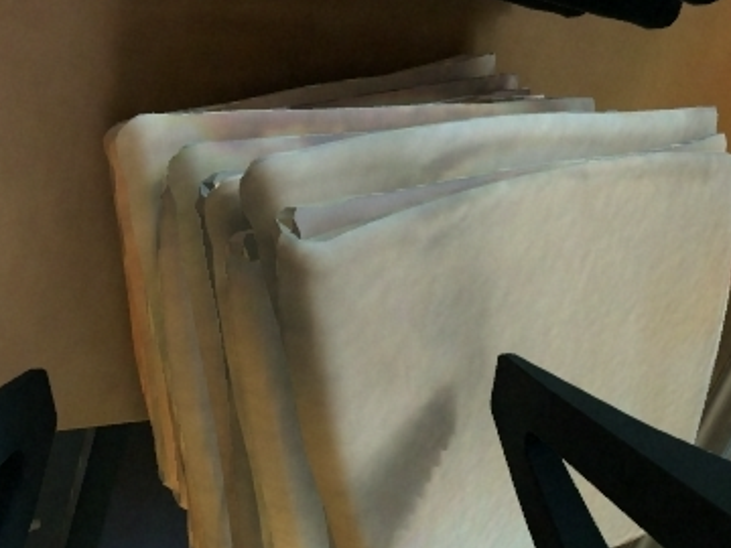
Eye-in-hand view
Identify whichever of pixel column 216, row 179 and pixel column 545, row 264 lies farther from the camera.
pixel column 545, row 264
Please tell me whether pixel column 187, row 220 or pixel column 96, row 37 is farther from the camera.
pixel column 96, row 37
If I'm looking through this camera, how far away is pixel column 699, row 33 in mm? Just the number.
389
Quick check: how far is pixel column 423, row 252 from pixel column 545, row 264 in mm? Just the number.
43
Can you tell how far pixel column 423, row 252 is from the camera in mm? Just the number.
105
what depth is pixel column 468, row 396 at
(Unit: mm) Just the number.
128
